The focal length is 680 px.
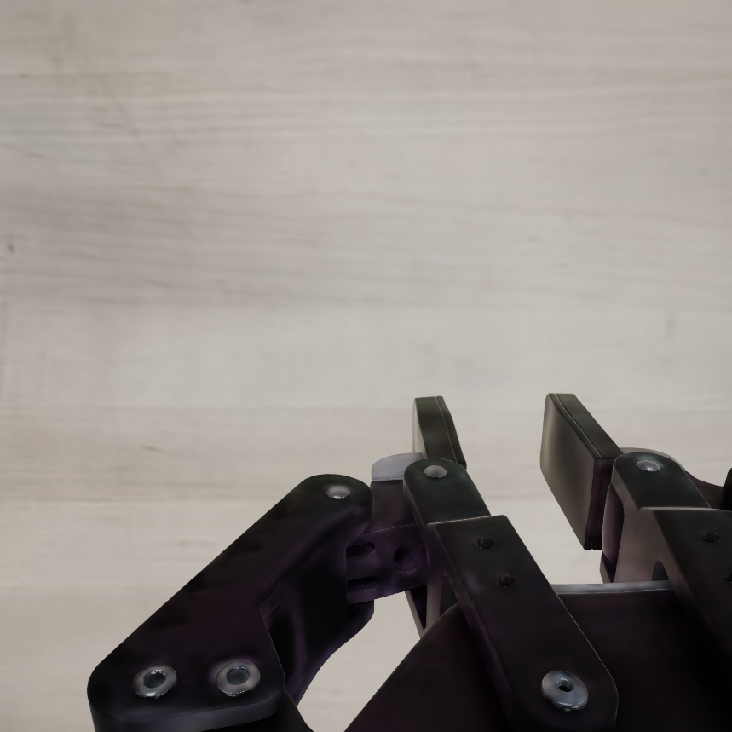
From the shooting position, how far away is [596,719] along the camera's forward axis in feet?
0.224

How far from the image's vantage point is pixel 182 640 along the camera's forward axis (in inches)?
3.37

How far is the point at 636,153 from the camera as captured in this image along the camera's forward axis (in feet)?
0.812

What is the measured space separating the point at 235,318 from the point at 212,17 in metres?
0.102

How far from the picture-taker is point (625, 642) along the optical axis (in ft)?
0.284

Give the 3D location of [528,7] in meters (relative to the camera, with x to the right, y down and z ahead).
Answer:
(0.054, -0.120, 0.231)

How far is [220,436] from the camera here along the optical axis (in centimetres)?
27.4

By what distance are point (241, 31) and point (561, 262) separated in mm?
140

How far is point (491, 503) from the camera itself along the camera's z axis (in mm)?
290

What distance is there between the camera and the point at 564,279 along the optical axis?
26.1 cm

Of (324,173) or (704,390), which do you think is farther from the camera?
(704,390)

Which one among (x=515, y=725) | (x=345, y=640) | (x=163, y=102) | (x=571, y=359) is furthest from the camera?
(x=571, y=359)

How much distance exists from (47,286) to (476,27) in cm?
17.8

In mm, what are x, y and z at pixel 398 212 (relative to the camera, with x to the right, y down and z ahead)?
(12, -56, 250)

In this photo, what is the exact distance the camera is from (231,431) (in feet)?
0.899

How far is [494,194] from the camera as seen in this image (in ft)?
0.818

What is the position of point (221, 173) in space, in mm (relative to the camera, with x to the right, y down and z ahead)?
(-51, -68, 243)

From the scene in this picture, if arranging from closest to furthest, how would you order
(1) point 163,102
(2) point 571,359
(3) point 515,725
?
(3) point 515,725
(1) point 163,102
(2) point 571,359

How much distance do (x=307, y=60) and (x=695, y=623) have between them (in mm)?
209

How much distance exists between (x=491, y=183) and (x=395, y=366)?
7.7 centimetres

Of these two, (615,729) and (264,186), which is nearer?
(615,729)

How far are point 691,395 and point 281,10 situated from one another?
214 mm

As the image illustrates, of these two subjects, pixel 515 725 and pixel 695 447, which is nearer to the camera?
pixel 515 725
